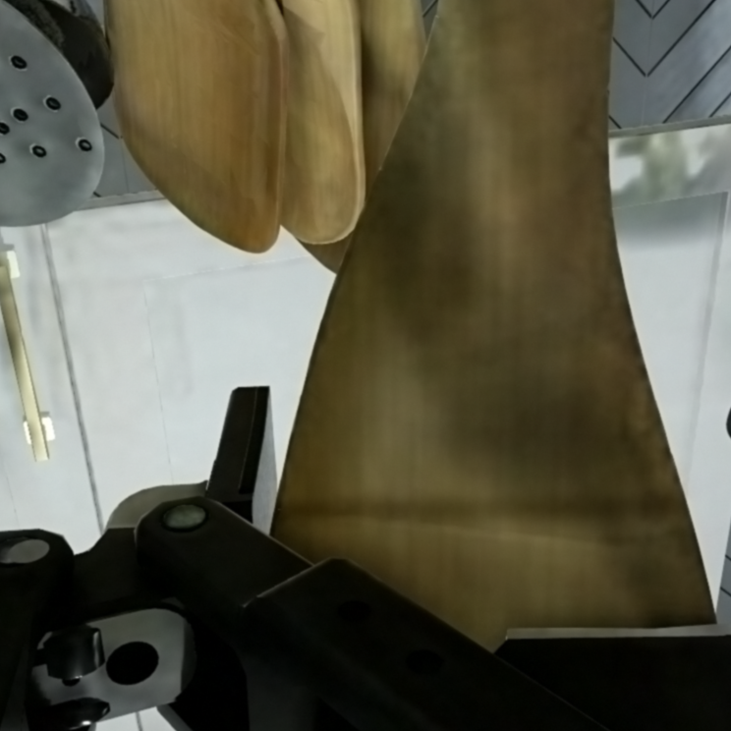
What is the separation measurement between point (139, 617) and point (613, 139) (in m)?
0.69

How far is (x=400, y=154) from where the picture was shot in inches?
3.93

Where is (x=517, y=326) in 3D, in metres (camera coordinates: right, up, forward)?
(0.016, 0.004, 0.101)

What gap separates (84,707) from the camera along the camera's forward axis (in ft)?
0.35

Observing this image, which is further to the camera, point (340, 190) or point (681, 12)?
point (681, 12)

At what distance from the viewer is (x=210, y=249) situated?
25.83 inches

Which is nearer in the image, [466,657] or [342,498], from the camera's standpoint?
[466,657]

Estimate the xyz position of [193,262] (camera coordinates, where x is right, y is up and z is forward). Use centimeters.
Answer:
(-12.2, 7.3, 65.6)

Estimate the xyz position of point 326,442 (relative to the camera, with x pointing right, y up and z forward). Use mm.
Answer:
(-5, -9, 110)

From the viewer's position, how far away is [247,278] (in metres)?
0.69

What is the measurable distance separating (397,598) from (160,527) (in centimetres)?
3.3

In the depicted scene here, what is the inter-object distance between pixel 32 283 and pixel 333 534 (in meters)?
0.56

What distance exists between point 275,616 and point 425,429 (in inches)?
1.15

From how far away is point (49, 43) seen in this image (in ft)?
0.71

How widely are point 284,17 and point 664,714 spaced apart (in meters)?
0.17

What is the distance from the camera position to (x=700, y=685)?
0.290ft

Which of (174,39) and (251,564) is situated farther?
(174,39)

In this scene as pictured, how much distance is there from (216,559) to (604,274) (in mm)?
51

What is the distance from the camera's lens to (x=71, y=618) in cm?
10.2

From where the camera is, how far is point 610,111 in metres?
1.08

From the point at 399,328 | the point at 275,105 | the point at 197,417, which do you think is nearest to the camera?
the point at 399,328

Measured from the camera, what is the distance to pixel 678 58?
1.08 metres

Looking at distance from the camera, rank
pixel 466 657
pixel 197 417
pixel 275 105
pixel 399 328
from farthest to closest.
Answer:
pixel 197 417, pixel 275 105, pixel 399 328, pixel 466 657
